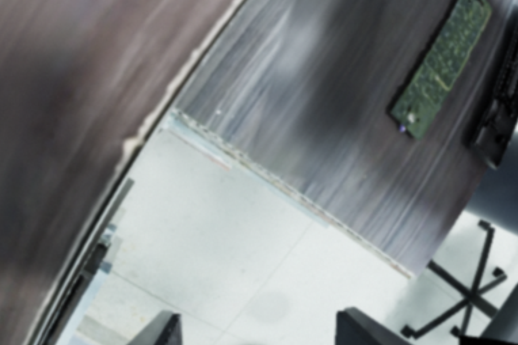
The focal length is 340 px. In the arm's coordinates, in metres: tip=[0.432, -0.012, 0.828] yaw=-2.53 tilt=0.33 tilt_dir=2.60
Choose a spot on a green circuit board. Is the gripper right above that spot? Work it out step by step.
Green circuit board: pixel (450, 60)
Spot straight below the gripper: (197, 128)
Gap right in the image ≈ 0.184 m
Gap up in the image ≈ 0.121 m
Image right, in the arm's axes = (cos(yaw), sin(yaw)) = (cos(-2.53), sin(-2.53)) = (-0.819, -0.574)
Image up, in the arm's axes = (-sin(yaw), cos(yaw)) = (0.574, -0.819)
Move = gap right × image right + gap up × image up = 0.184 × (-0.819, -0.574) + 0.121 × (0.574, -0.819) = (-0.081, -0.205) m
New position = tip + move = (0.432, -0.012) + (-0.081, -0.205) = (0.351, -0.217) m
Distance to move = √((-0.081)² + (-0.205)²) = 0.220 m
Lined up (within 0.02 m)? 0.220 ≥ 0.02, so no
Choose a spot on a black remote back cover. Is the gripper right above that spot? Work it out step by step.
Black remote back cover: pixel (517, 84)
Spot straight below the gripper: (197, 128)
Gap right in the image ≈ 0.278 m
Gap up in the image ≈ 0.111 m
Image right, in the arm's axes = (cos(yaw), sin(yaw)) = (cos(-2.53), sin(-2.53)) = (-0.819, -0.574)
Image up, in the arm's axes = (-sin(yaw), cos(yaw)) = (0.574, -0.819)
Move = gap right × image right + gap up × image up = 0.278 × (-0.819, -0.574) + 0.111 × (0.574, -0.819) = (-0.164, -0.250) m
New position = tip + move = (0.432, -0.012) + (-0.164, -0.250) = (0.268, -0.262) m
Distance to move = √((-0.164)² + (-0.250)²) = 0.299 m
Lined up (within 0.02 m)? 0.299 ≥ 0.02, so no
